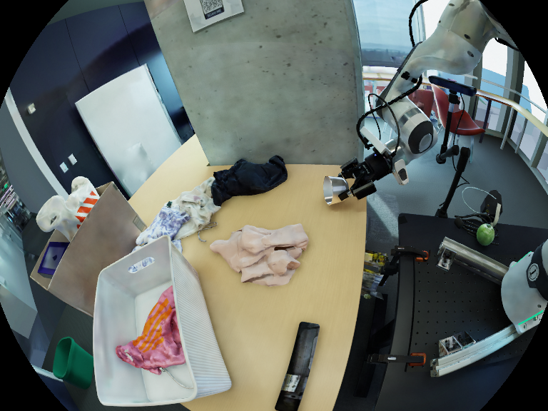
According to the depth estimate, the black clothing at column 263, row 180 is seventy-five centimetres from the camera.
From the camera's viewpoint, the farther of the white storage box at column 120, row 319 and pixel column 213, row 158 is pixel column 213, row 158.
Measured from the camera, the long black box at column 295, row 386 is twenty-seven centimetres away.
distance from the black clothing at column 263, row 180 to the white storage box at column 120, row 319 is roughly sixty-eight centimetres
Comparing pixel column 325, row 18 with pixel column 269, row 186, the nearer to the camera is pixel column 325, row 18.
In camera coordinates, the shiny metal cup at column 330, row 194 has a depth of sixty-one centimetres.
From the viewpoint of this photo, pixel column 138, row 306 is forty-nine centimetres away.
